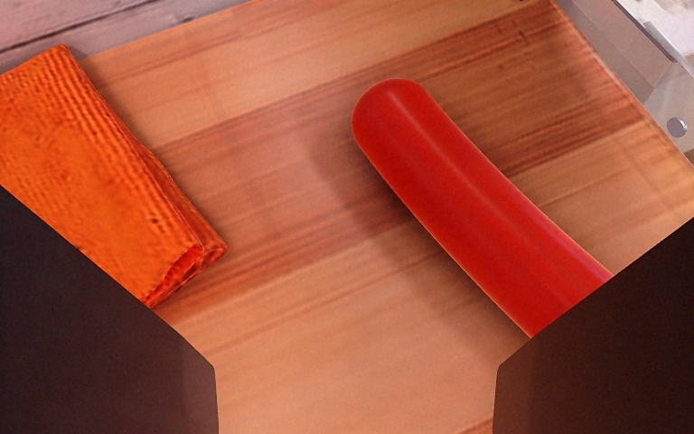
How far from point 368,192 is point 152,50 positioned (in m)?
0.098

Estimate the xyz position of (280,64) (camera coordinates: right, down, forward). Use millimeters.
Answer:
(-24, -54, 198)

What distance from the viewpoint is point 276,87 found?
19.4 centimetres

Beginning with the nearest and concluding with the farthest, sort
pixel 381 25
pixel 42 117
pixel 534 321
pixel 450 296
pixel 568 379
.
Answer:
pixel 568 379, pixel 534 321, pixel 450 296, pixel 42 117, pixel 381 25

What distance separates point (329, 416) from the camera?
14.8cm

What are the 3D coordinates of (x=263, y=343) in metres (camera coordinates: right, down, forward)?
(-0.023, 0.035, 0.157)

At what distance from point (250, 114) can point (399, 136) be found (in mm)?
60

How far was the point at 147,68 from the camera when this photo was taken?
20.0 cm

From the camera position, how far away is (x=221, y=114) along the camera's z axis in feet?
0.624

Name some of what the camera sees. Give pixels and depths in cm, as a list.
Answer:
- red hot dog (525,279): 13.7 cm

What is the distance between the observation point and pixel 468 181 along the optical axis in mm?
146

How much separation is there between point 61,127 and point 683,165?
197mm

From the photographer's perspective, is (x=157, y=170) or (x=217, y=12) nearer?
(x=157, y=170)

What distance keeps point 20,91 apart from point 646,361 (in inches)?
7.82

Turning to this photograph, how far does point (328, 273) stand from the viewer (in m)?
0.165

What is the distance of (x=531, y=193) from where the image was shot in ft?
0.567

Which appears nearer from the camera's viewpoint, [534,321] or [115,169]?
[534,321]

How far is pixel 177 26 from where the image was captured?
0.208 meters
